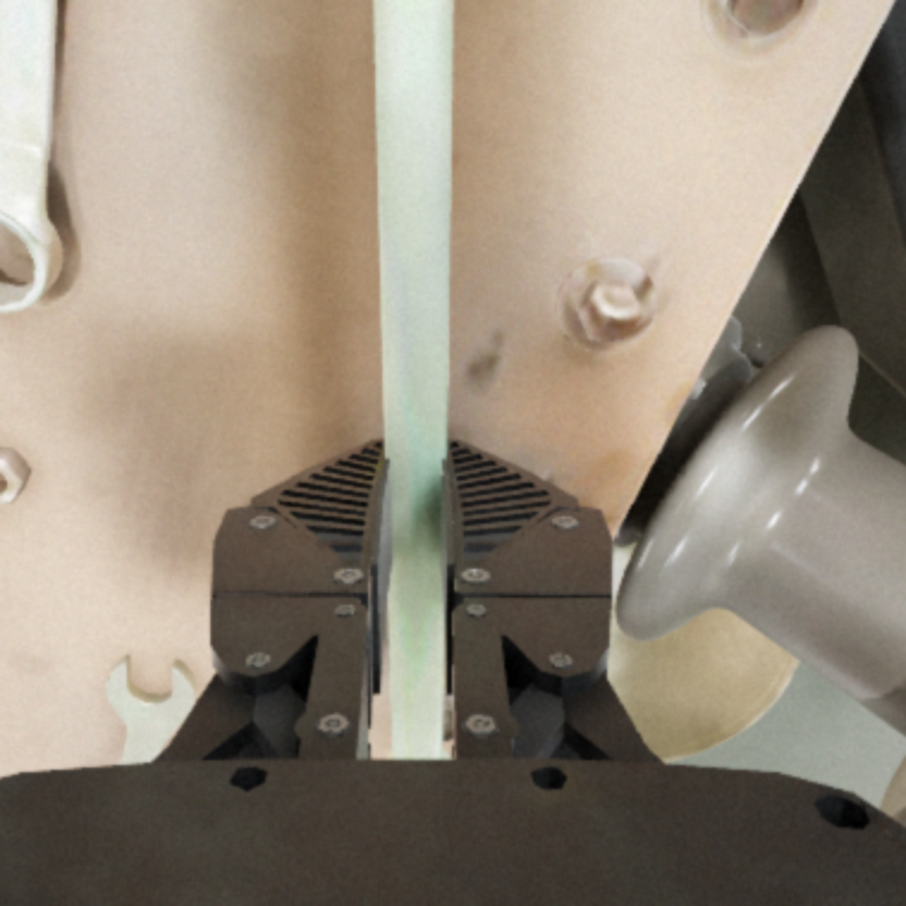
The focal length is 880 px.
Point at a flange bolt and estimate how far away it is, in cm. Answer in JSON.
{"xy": [613, 304], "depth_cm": 21.1}
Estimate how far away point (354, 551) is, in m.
0.150
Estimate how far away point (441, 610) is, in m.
0.211
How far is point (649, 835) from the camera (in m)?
0.065
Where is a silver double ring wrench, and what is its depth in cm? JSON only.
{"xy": [13, 194], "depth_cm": 19.2}
